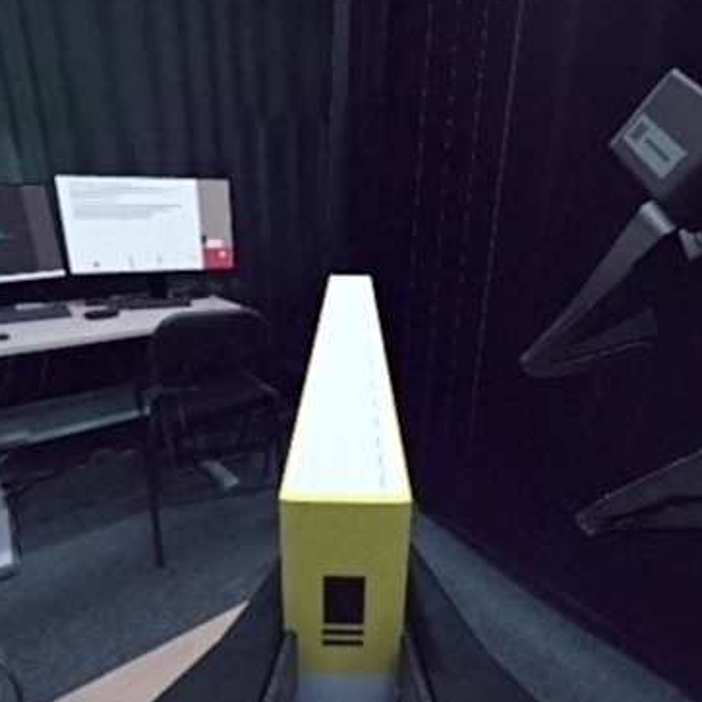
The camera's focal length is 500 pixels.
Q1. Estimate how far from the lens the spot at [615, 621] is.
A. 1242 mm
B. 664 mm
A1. A. 1242 mm

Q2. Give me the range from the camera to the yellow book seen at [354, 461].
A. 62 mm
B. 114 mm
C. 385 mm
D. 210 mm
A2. A. 62 mm

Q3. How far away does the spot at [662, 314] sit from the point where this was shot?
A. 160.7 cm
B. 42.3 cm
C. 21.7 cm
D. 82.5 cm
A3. C. 21.7 cm

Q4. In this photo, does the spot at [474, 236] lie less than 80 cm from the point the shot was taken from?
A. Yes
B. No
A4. B. No

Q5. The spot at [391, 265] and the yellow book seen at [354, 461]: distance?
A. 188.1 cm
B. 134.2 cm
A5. A. 188.1 cm

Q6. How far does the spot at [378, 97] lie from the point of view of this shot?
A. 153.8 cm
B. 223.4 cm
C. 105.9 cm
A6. A. 153.8 cm

